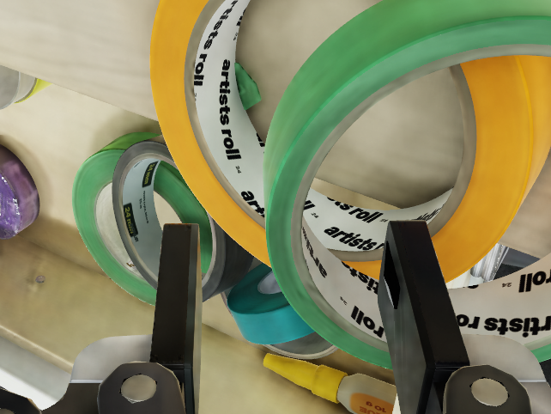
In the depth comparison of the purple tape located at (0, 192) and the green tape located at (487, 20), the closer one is the green tape.
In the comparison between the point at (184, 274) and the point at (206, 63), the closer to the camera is the point at (184, 274).
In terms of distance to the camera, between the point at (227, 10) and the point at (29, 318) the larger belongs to the point at (29, 318).
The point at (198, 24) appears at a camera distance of 20.5 centimetres.
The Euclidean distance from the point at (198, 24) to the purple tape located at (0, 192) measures 40.3 centimetres.
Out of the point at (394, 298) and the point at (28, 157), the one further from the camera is the point at (28, 157).
